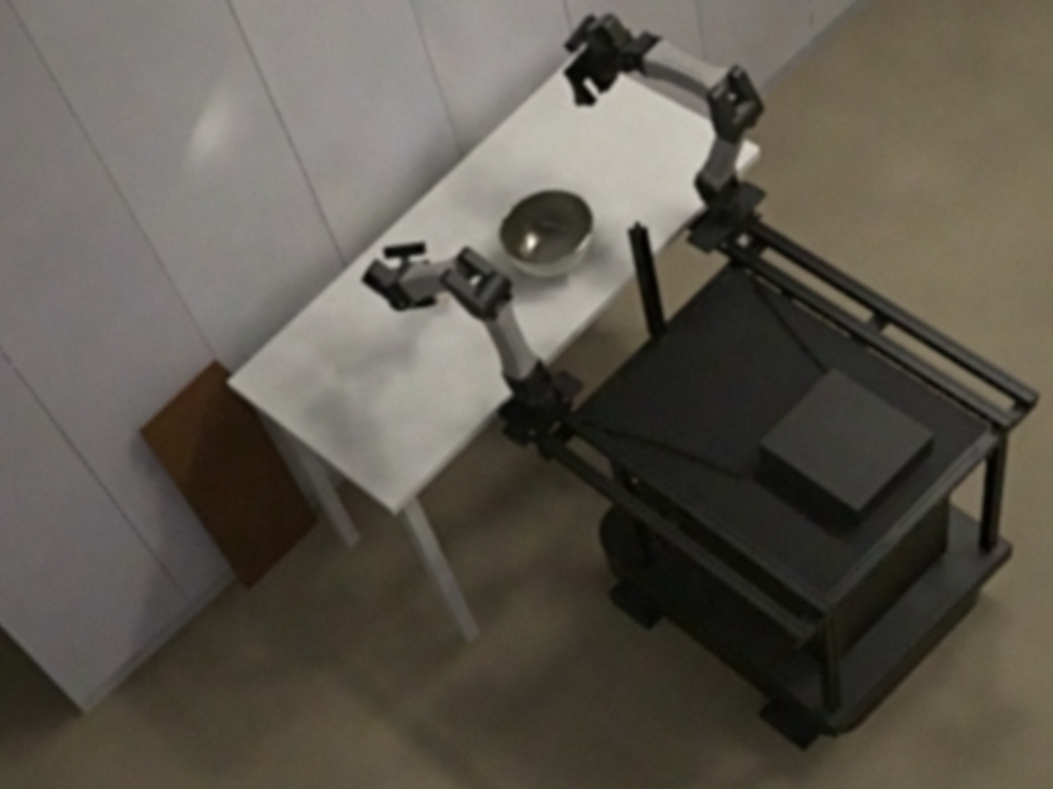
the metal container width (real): 0.22 m
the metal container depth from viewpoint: 4.06 m
